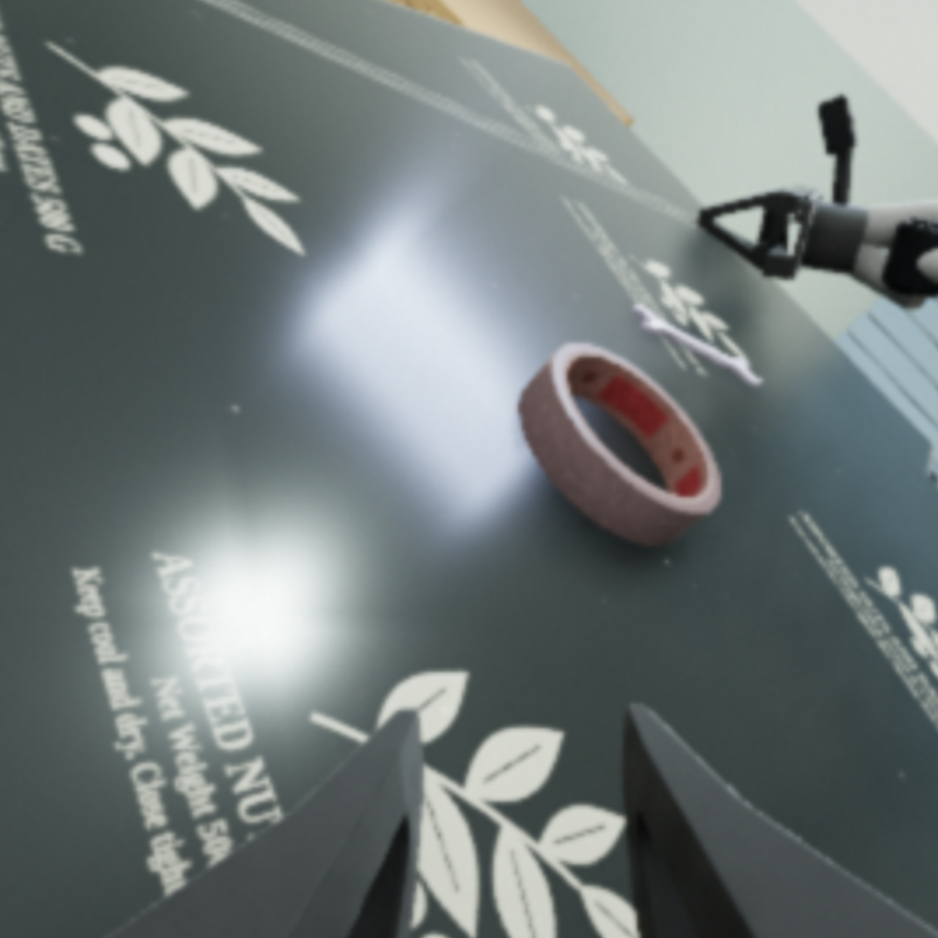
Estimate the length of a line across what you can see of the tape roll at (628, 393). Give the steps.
True span ≈ 9.1 cm
Edges: (539, 368), (696, 524)
Apparent span = √((696 - 539)² + (524 - 368)²) = 221 px
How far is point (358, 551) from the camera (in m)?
0.228
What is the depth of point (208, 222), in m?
0.279
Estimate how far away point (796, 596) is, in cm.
38.4
